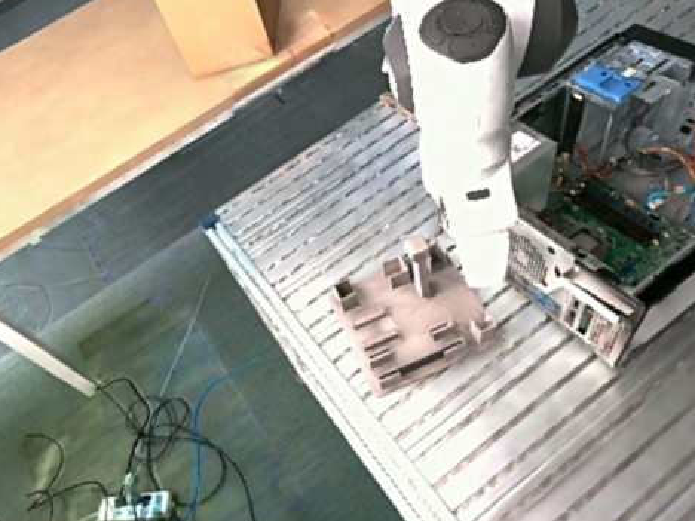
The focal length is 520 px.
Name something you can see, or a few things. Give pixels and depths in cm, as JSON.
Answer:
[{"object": "parts holder", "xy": [416, 297], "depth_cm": 88.6}, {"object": "big carton", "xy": [224, 23], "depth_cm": 144.6}, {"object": "socket strip", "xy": [116, 511], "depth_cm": 160.3}]

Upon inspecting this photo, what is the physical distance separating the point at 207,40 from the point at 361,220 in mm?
846

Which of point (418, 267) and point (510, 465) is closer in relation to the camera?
point (510, 465)

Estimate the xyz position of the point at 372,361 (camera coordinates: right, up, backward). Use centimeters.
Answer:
(3.5, -15.6, -80.8)

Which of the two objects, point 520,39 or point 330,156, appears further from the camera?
point 330,156

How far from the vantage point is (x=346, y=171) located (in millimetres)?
1098

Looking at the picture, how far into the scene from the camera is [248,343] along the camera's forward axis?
6.265ft

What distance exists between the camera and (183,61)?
1635mm

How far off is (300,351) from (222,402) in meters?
1.045

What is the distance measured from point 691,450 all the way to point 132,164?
4.450 ft

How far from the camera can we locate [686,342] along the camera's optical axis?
0.774 meters

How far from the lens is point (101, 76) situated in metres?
1.691

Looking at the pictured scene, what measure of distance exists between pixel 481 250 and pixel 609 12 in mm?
1000

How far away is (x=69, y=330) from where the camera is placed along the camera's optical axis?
6.911 feet

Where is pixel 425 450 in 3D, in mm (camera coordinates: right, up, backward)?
(107, -268, -748)

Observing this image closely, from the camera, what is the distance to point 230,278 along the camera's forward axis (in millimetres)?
2103

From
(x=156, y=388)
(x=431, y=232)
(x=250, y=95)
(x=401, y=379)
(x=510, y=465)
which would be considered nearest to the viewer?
(x=510, y=465)

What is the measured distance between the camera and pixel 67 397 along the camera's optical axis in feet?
6.296
